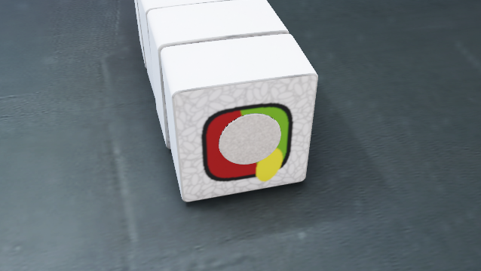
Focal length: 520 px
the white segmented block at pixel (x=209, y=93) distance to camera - 12.5 cm.
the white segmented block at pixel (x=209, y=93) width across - 3.8 cm.
